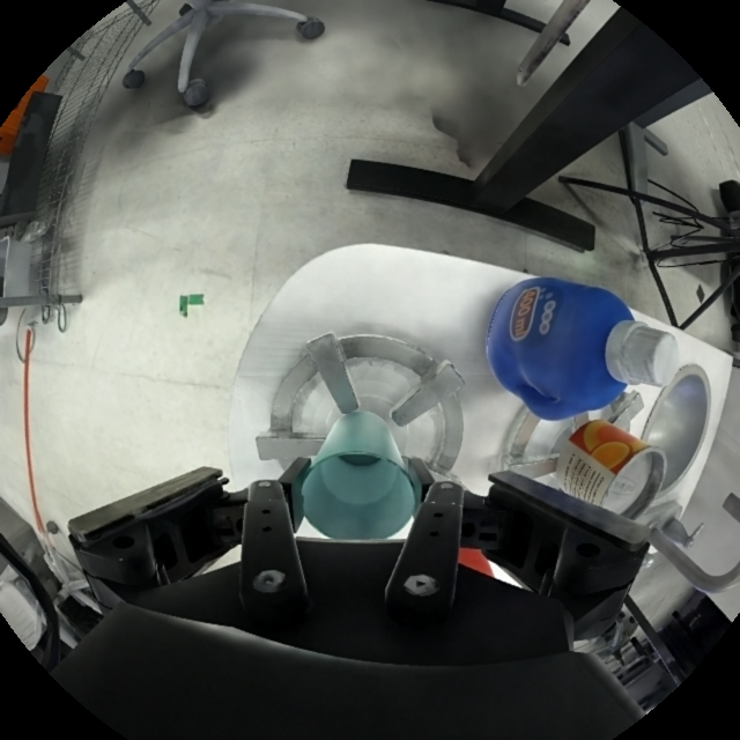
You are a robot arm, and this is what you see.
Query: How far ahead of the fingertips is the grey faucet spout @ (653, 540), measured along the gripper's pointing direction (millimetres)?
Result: approx. 57 mm
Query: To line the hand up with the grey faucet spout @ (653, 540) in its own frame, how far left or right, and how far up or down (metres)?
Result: right 0.334 m, then down 0.146 m
